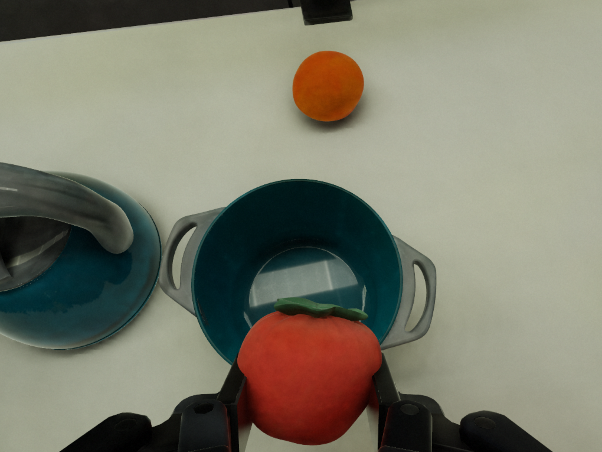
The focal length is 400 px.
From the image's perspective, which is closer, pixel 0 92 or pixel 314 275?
pixel 314 275

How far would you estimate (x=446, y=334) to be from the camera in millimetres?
274

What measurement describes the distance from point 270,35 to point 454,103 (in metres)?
0.178

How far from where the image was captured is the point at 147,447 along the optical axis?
10.0cm

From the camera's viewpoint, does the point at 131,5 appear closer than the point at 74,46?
No

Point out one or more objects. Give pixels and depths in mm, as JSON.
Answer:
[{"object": "teal kettle", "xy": [69, 305], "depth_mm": 247}, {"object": "orange toy fruit", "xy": [324, 89], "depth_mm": 308}, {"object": "toy strawberry", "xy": [327, 392], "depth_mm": 122}, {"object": "teal pot", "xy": [337, 260], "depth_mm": 297}]

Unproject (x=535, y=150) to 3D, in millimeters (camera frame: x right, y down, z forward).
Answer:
(193, -62, 320)

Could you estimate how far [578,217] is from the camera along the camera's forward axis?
29.8 centimetres

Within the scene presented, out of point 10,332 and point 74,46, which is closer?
point 10,332

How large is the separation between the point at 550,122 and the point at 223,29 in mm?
301

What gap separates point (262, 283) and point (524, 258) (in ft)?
0.648

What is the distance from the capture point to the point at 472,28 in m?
0.368

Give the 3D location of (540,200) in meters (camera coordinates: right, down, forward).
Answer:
(0.189, -0.020, 0.305)

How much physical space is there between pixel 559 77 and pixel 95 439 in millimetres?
413

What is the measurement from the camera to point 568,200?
0.303 meters

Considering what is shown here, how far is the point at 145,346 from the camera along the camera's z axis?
28.6 cm

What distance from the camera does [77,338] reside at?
26.9 cm

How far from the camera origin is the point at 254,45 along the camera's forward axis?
0.376m
